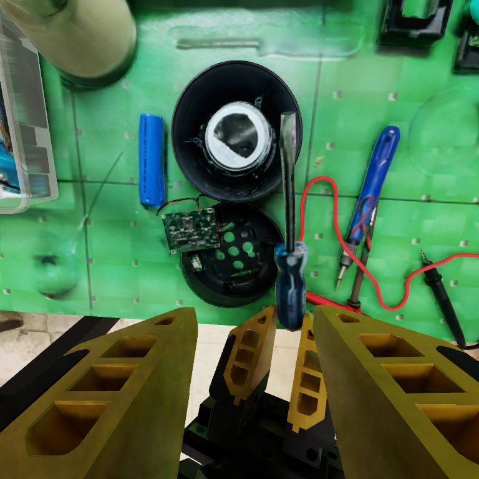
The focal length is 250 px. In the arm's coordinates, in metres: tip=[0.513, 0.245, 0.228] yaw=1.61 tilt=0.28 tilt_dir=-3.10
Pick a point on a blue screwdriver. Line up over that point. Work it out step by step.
Blue screwdriver: pixel (292, 308)
Where the gripper would land: (250, 230)
Offset right in the picture ≈ 0.025 m
Offset up in the picture ≈ -0.033 m
Picture right, in the arm's axes = (cos(yaw), sin(yaw)) = (cos(1.61), sin(1.61)) = (-0.039, 0.999)
Picture up, in the arm's axes = (-sin(yaw), cos(yaw)) = (-0.999, -0.039)
Move = offset right × picture right + offset up × picture up = 0.025 × (-0.039, 0.999) + (-0.033) × (-0.999, -0.039) = (0.032, 0.026) m
Goal = tip + move = (0.513, 0.245) + (0.032, 0.026) = (0.545, 0.271) m
Distance to move = √(0.032² + 0.026²) = 0.041 m
Lined up before moving (within 0.02 m)? 0.041 ≥ 0.02, so no
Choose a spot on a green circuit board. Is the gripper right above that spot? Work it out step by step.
Green circuit board: pixel (186, 231)
Where the gripper would land: (250, 230)
Offset right in the picture ≈ -0.057 m
Offset up in the picture ≈ 0.005 m
Picture right, in the arm's axes = (cos(yaw), sin(yaw)) = (cos(1.61), sin(1.61)) = (-0.039, 0.999)
Picture up, in the arm's axes = (-sin(yaw), cos(yaw)) = (-0.999, -0.039)
Move = offset right × picture right + offset up × picture up = -0.057 × (-0.039, 0.999) + 0.005 × (-0.999, -0.039) = (-0.003, -0.057) m
Goal = tip + move = (0.513, 0.245) + (-0.003, -0.057) = (0.510, 0.188) m
Distance to move = √((-0.003)² + (-0.057)²) = 0.057 m
Lined up (within 0.02 m)? 0.057 ≥ 0.02, so no
